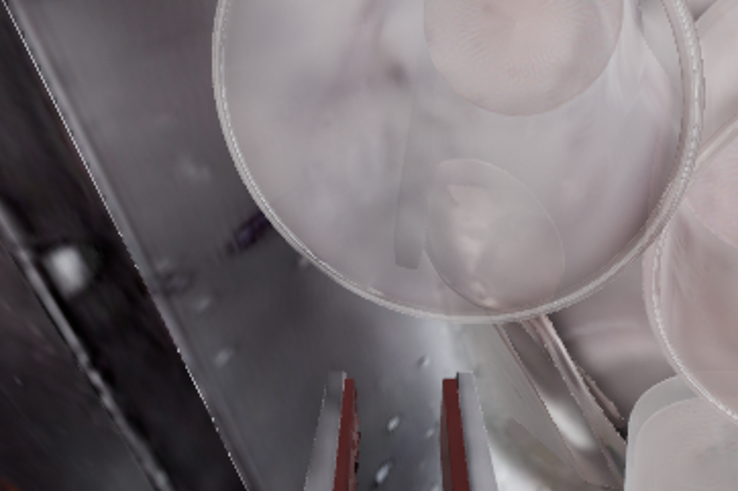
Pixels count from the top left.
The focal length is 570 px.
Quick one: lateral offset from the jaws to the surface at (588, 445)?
right 7.8 centimeters
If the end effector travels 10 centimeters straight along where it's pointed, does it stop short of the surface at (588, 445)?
no
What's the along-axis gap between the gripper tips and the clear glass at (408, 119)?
approximately 4.0 centimeters
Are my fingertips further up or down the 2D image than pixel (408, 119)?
down
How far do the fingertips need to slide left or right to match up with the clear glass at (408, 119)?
right 0.2 centimeters
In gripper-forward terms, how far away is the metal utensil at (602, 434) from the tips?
approximately 5.5 centimeters
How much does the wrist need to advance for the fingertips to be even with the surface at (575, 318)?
approximately 7.0 centimeters
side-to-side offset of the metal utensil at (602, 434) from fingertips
right 7.8 centimeters
